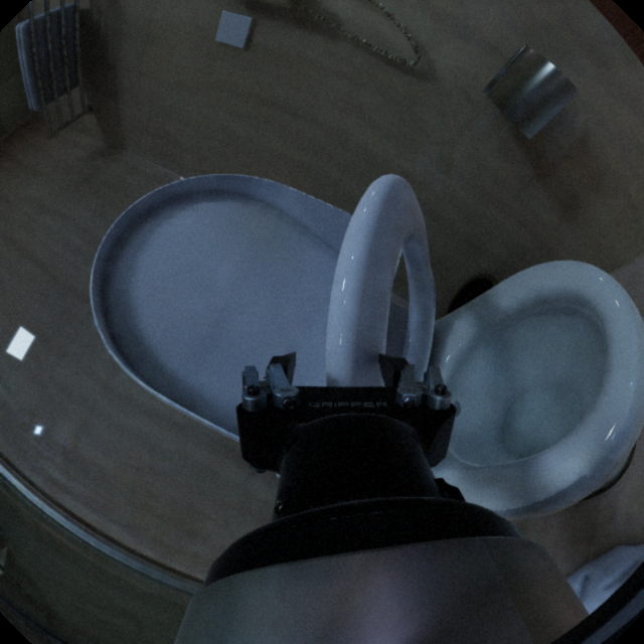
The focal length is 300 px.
Q1. Between the toilet seat @ [359, 291] and pixel [229, 218], what's the distance? A rough figure will do.
A1. 0.38 meters

Q2. Let me know the depth of pixel [356, 447]. A rough figure will do.
A2. 0.07 meters

Q3. What's the camera depth reading for pixel [482, 313]? A rough figure will do.
A3. 0.48 meters

Q4. What depth does the camera see pixel [405, 26] at? A rough figure will do.
A4. 0.36 meters

Q5. Camera distance of the toilet seat @ [359, 291]? A rough figure will do.
A5. 0.21 meters

Q6. How far into the scene is pixel [451, 333], counting from the camera? A rough figure will do.
A6. 0.54 meters

Q7. is pixel [104, 138] behind pixel [203, 115] depth-wise
True or false?
A7. True

Q8. Estimate depth: pixel [229, 218]. A rough figure will do.
A8. 0.50 meters

